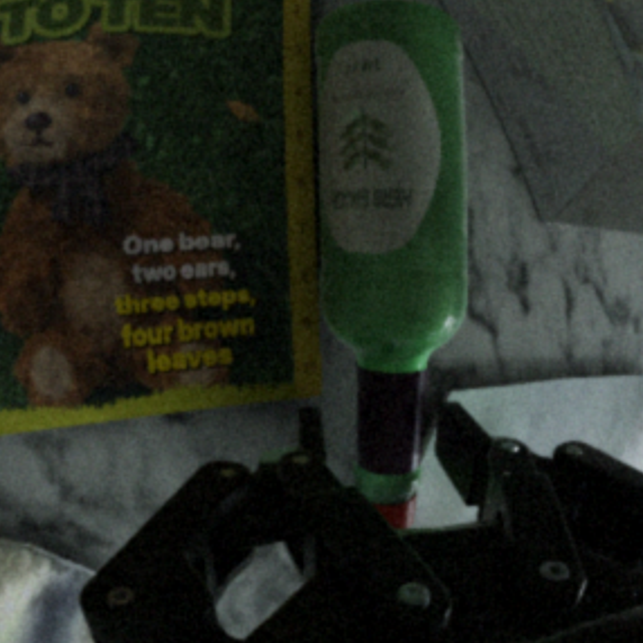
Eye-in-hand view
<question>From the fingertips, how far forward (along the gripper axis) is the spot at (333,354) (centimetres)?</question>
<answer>About 1.4 centimetres</answer>
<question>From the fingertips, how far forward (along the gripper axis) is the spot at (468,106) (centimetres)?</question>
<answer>About 4.2 centimetres</answer>
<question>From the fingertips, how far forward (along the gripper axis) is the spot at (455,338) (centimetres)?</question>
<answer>About 3.7 centimetres</answer>
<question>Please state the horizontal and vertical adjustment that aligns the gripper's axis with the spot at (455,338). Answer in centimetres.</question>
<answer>Right: 4.1 centimetres; up: 2.4 centimetres</answer>
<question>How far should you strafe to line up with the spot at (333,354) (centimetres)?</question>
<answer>Left: 1.5 centimetres</answer>
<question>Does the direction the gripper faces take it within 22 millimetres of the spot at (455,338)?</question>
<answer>No</answer>
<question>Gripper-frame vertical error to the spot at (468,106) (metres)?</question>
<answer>Up: 0.125 metres</answer>
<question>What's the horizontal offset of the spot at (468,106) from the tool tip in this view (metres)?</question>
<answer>Right: 0.046 metres</answer>
